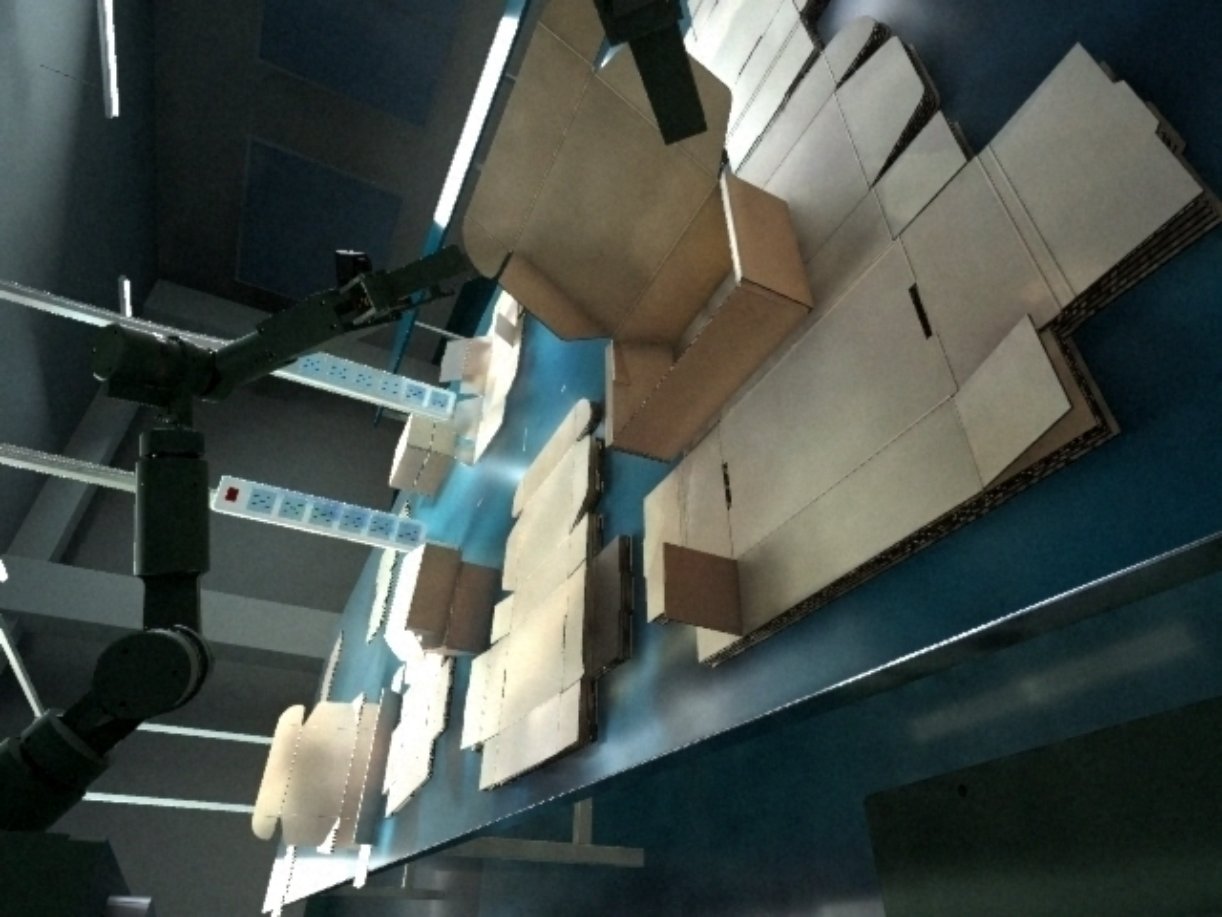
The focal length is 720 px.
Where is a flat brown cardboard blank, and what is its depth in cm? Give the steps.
Location: (818, 509)
Opposite edges: (701, 626), (1012, 116)
Span in pixels = √((1012 − 701)² + (626 − 116)²) = 597 px
True span ≈ 30.2 cm
Depth = focal length × true span ÷ span in pixels = 720 × 30.2 ÷ 597 = 36.4 cm
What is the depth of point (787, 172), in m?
0.519
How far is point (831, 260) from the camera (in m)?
0.438
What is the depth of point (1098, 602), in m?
0.268
